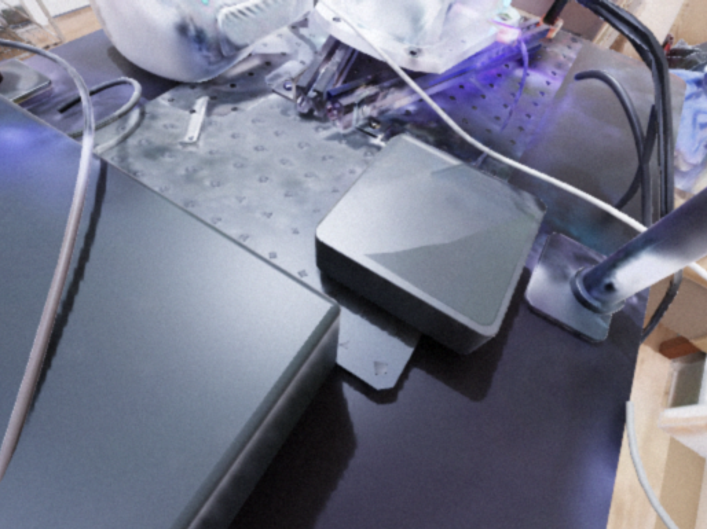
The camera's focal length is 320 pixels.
[request] Am I right that the small computer is wider than 0.15m? Answer yes or no.
[reply] no
[request] What's the depth to the small computer? Tell me briefly.
[reply] Approximately 0.194m.
